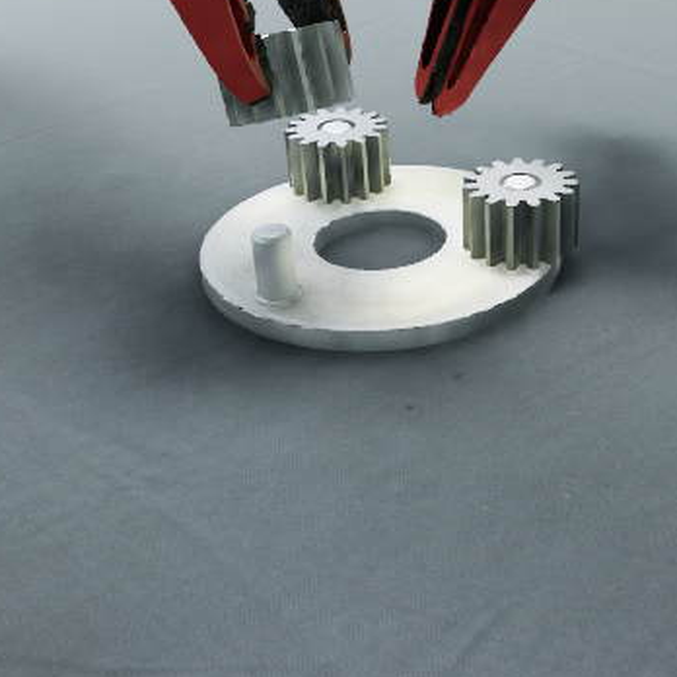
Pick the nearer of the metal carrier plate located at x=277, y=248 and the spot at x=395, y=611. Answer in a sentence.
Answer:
Checking the metal carrier plate located at x=277, y=248 against the spot at x=395, y=611, the one with less depth is the spot at x=395, y=611.
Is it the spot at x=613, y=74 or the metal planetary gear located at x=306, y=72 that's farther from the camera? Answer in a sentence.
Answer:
Comparing how far the spot at x=613, y=74 and the metal planetary gear located at x=306, y=72 are from the camera, the farther is the spot at x=613, y=74.
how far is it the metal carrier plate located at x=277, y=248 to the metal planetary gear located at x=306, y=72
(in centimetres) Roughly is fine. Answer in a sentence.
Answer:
The straight-line distance between the metal carrier plate located at x=277, y=248 and the metal planetary gear located at x=306, y=72 is 6 centimetres.
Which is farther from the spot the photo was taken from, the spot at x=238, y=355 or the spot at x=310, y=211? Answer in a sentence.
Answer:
Looking at the spot at x=238, y=355 and the spot at x=310, y=211, the one further back is the spot at x=310, y=211.
